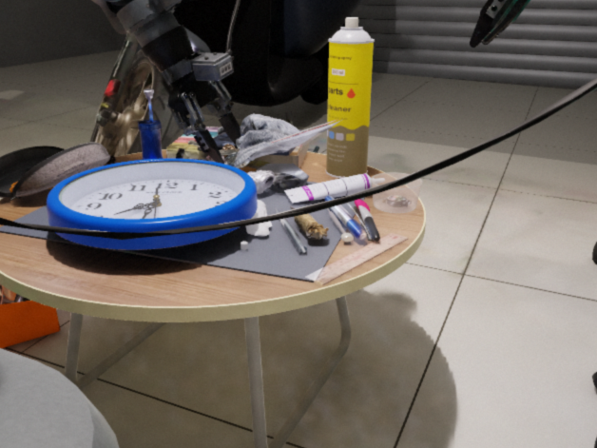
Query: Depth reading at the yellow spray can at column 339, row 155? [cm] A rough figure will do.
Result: 92
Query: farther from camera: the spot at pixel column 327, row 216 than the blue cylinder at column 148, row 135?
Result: no
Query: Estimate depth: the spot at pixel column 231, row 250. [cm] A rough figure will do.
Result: 68
